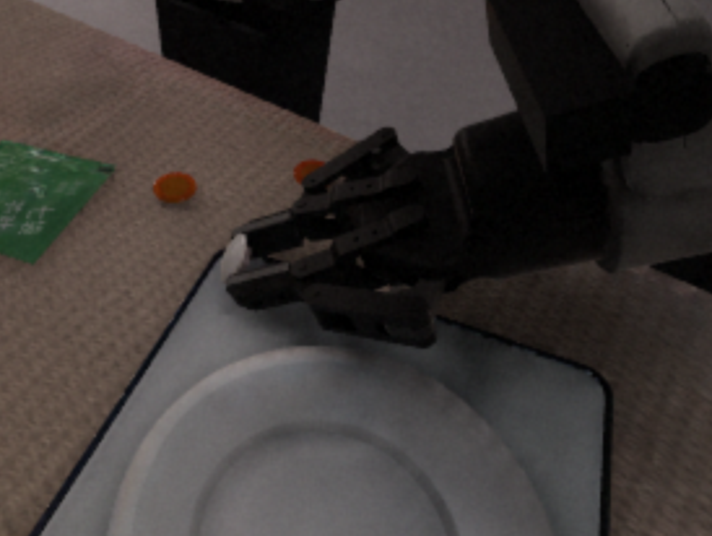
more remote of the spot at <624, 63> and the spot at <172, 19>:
the spot at <172, 19>
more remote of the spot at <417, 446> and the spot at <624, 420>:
the spot at <624, 420>
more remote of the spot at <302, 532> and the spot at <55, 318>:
the spot at <55, 318>
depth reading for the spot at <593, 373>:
30.8 centimetres
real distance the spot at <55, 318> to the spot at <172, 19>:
40.4 centimetres
